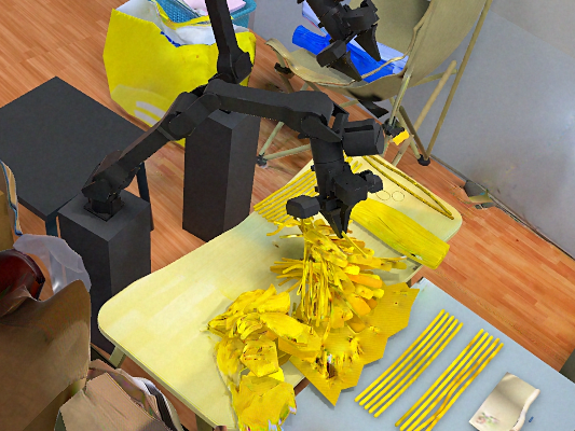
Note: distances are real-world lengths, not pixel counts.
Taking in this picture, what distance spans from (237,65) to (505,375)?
92.3 cm

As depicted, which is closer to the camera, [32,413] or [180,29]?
[32,413]

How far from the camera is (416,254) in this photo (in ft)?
5.617

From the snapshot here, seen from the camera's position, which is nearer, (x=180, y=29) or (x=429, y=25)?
(x=429, y=25)

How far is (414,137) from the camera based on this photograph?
2466 millimetres

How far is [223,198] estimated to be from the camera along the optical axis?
2145 mm

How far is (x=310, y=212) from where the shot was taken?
1.424 metres

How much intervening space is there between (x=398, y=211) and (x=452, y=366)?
0.379 m

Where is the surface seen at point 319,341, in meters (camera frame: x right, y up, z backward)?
(0.060, -0.231, -1.468)

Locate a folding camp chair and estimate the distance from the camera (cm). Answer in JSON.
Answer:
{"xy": [426, 40], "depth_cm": 197.9}

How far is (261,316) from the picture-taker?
1465 millimetres

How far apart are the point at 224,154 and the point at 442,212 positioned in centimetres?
57.2

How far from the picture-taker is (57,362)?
4.343 feet

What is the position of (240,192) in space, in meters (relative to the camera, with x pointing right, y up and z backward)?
(-0.131, 0.064, -2.208)

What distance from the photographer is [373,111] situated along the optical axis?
219.8cm

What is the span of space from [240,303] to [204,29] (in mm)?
1224

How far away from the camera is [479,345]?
1611mm

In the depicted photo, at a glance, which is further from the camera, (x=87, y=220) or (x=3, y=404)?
(x=87, y=220)
